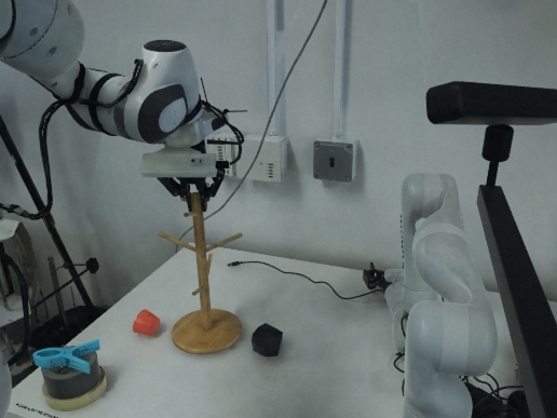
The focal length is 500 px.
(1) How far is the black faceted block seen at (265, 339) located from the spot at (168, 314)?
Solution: 12.0 inches.
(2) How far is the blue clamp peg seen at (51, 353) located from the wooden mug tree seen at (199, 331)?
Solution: 12.4 inches.
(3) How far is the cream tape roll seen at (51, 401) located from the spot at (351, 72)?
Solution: 38.9 inches.
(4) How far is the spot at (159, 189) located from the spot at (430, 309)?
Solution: 44.7 inches.
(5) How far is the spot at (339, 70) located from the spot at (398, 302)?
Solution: 23.1 inches.
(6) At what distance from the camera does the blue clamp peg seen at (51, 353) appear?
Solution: 39.0 inches.
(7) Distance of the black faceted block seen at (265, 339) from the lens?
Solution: 42.0 inches.
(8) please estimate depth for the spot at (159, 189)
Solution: 63.0 inches.
